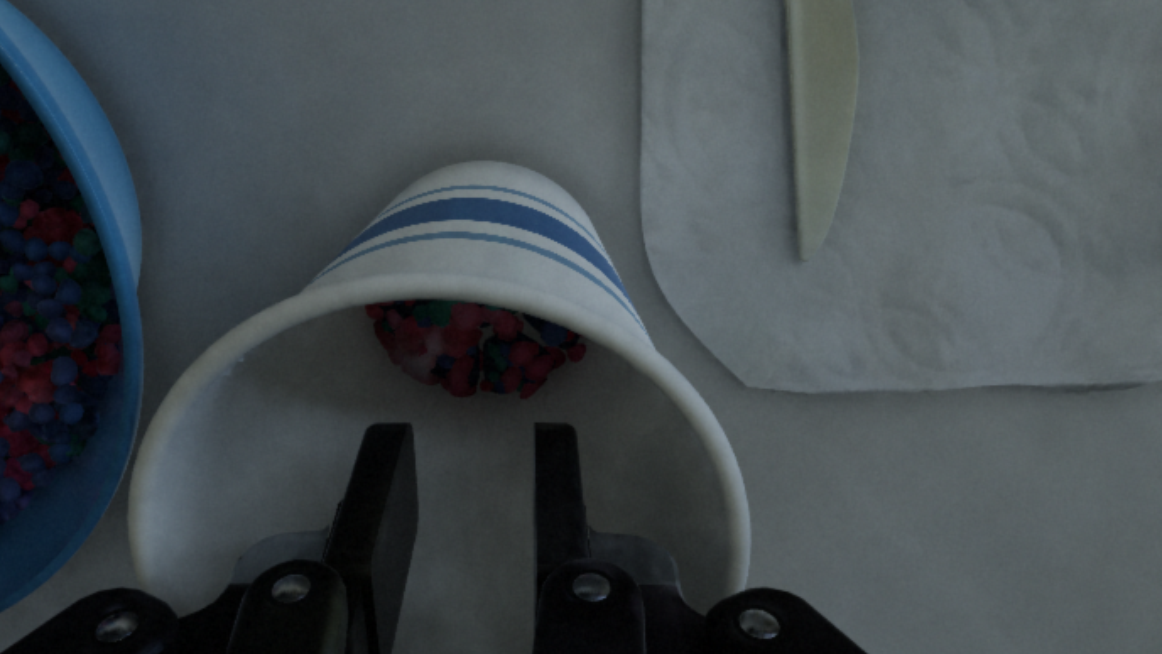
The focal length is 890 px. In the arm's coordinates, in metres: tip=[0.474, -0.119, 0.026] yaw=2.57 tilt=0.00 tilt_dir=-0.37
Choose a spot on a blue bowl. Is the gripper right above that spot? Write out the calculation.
Blue bowl: at (36, 543)
Spot straight below the gripper: (494, 295)
Gap right in the image ≈ -0.101 m
Gap up in the image ≈ -0.044 m
Image right, in the arm's axes = (cos(yaw), sin(yaw)) = (cos(2.57), sin(2.57)) = (-0.841, 0.541)
Image up, in the arm's axes = (-sin(yaw), cos(yaw)) = (-0.541, -0.841)
Move = gap right × image right + gap up × image up = -0.101 × (-0.841, 0.541) + (-0.044) × (-0.541, -0.841) = (0.109, -0.018) m
New position = tip + move = (0.474, -0.119) + (0.109, -0.018) = (0.583, -0.137) m
Length of the move = √(0.109² + (-0.018)²) = 0.110 m
Lined up (within 0.02 m)? 0.110 ≥ 0.02, so no
